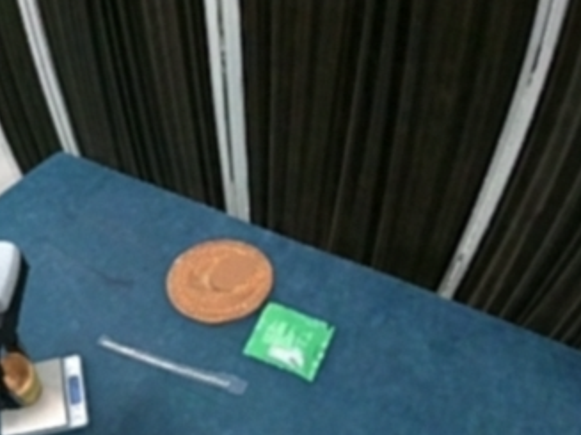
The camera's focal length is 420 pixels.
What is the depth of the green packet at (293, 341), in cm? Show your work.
Real span: about 9.7 cm
Edge pixels: (255, 325), (323, 354)
Apparent span = sqrt((323 - 255)^2 + (354 - 325)^2) = 74 px
Depth = focal length * real span / apparent span = 420 * 9.7 / 74 = 55.1 cm
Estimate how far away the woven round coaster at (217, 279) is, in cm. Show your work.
Real span: about 15.6 cm
Edge pixels: (167, 281), (273, 281)
Apparent span = 273 - 167 = 106 px
Depth = focal length * real span / apparent span = 420 * 15.6 / 106 = 61.8 cm
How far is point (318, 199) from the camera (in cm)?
74.7
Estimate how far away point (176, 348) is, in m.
0.528
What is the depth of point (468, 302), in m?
0.779
